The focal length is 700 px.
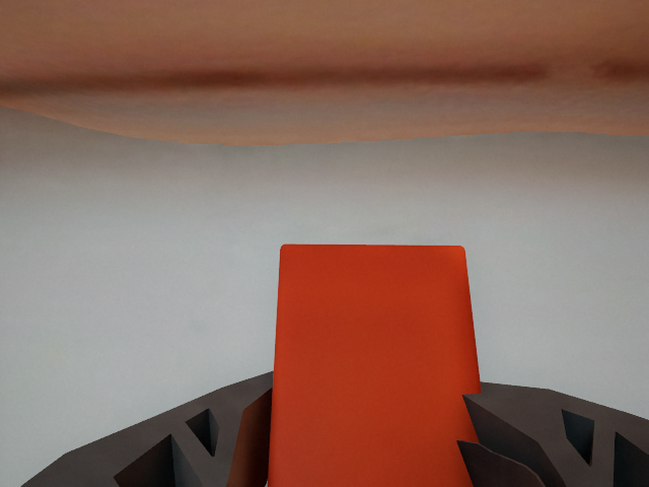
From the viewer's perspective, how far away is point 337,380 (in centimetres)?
9.3

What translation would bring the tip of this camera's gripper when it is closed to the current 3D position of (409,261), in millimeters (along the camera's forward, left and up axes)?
(0, -6, 25)

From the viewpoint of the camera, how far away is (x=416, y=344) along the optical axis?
9.6 cm

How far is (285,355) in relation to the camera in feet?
0.312

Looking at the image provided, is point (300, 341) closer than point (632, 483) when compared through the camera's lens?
No

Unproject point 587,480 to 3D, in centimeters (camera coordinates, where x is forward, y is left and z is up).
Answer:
(6.6, -2.5, -2.3)

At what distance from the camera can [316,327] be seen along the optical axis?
9.8cm

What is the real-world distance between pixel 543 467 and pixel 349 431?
0.026m

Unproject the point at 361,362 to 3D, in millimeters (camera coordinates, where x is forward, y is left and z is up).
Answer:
(95, -5, -16)

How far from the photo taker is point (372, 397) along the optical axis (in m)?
0.092

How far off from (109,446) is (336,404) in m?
0.030

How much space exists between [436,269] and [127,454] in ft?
0.167

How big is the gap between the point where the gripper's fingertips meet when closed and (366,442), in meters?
0.014

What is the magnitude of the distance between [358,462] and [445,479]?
0.011 m

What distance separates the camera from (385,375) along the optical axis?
9.4 cm

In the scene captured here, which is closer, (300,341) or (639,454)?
(639,454)

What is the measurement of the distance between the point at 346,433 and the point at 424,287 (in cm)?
2.4

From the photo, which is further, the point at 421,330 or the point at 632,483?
the point at 421,330

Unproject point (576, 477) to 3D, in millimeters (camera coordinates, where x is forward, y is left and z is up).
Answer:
(67, -24, -22)

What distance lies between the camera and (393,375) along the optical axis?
9.4 centimetres

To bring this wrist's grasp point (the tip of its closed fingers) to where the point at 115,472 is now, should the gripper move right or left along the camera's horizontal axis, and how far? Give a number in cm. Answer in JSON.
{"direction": "left", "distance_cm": 2.8}

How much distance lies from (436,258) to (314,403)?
0.029 metres

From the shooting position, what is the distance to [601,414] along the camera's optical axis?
84mm

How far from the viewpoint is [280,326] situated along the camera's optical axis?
98 millimetres
